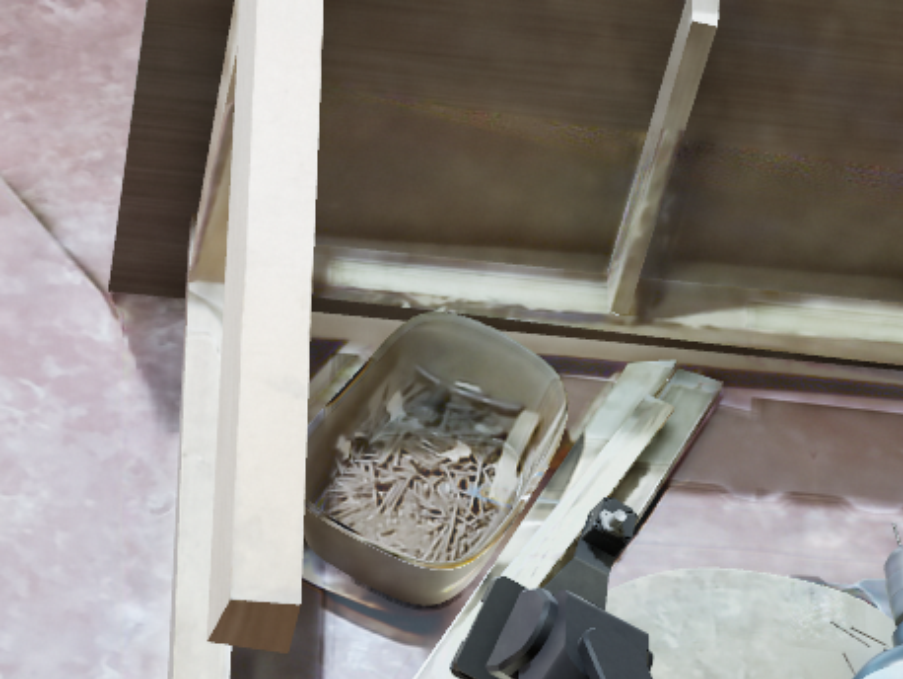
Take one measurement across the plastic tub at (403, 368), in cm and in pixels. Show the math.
Physical size: about 15.8 cm
Edge pixels: (336, 393), (518, 516)
Size in pixels = sqrt((518 - 336)^2 + (516 - 393)^2) = 220 px
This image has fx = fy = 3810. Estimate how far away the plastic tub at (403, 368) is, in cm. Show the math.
Depth = focal length * physical size / size in pixels = 3810 * 15.8 / 220 = 273.6 cm
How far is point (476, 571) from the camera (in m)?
2.618
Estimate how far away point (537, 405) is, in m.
2.690
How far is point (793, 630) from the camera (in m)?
2.586
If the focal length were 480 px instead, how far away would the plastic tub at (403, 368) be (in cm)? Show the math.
Depth = focal length * physical size / size in pixels = 480 * 15.8 / 220 = 34.5 cm
